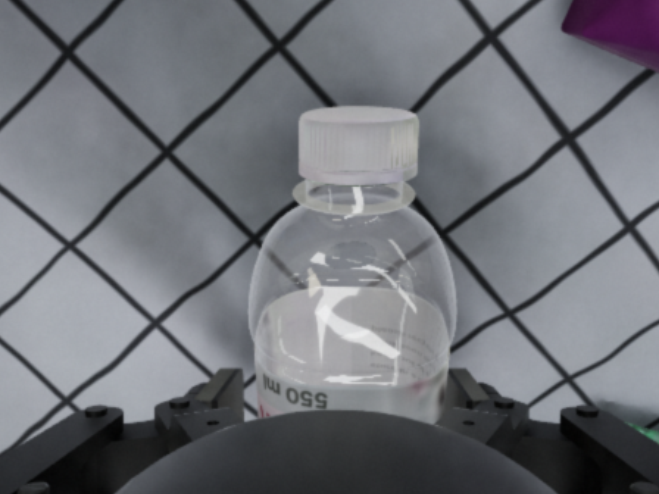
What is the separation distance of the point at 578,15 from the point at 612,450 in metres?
0.111

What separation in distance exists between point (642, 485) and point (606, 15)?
4.28 inches

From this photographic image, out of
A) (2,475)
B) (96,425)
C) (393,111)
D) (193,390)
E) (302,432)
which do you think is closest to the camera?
(302,432)

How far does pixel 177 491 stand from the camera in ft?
0.179

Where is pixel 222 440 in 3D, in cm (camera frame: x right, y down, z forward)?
(-1.1, 2.0, 6.5)

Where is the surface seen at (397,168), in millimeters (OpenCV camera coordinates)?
(17, -19, 148)

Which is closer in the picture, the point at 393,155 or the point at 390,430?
the point at 390,430

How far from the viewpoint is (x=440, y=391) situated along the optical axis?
166 millimetres

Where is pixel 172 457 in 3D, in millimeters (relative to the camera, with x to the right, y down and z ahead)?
(-17, 23, 67)

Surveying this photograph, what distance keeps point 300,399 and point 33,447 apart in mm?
62

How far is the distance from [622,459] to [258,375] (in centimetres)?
9.3

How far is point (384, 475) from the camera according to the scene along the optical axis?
0.170 feet

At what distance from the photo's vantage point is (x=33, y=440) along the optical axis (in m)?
0.130

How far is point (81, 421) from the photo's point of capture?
0.141 metres

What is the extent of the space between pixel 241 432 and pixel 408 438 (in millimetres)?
18

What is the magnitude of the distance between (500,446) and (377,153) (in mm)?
70

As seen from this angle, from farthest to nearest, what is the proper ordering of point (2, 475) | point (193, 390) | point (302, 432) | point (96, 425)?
point (193, 390) → point (96, 425) → point (2, 475) → point (302, 432)

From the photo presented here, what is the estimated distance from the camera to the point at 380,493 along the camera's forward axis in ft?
0.159

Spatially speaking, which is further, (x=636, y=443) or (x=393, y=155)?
(x=393, y=155)

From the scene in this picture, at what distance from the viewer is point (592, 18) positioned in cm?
15.3

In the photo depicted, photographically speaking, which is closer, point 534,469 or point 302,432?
point 302,432

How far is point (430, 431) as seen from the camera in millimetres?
65

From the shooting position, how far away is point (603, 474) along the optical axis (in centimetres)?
12.3
